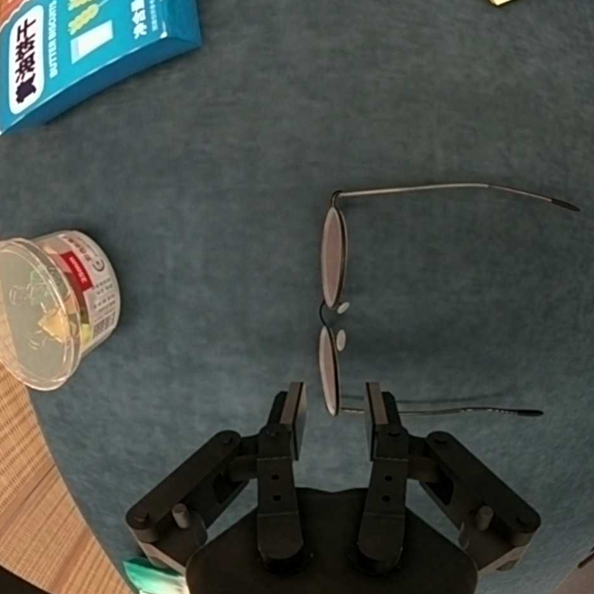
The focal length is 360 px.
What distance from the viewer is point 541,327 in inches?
8.28

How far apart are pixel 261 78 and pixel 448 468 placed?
21.5 centimetres

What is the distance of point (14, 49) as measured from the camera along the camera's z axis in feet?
0.481

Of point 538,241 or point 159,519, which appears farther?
point 538,241

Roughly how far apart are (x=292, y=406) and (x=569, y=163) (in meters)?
0.223

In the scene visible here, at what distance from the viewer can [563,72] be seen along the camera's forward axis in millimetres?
154

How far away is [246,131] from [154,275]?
0.359 feet

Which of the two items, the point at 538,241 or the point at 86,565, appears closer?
the point at 538,241

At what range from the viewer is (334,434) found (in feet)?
0.831

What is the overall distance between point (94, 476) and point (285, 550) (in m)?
0.338

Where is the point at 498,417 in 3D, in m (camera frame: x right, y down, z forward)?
(0.153, 0.094, 0.236)

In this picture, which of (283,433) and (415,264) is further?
(415,264)

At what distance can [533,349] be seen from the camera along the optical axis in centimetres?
21.6

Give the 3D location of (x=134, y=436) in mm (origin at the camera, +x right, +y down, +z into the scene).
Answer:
(-144, 121, 279)

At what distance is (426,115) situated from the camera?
0.588 ft

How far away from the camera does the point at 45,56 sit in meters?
0.148

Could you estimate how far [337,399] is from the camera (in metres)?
0.185
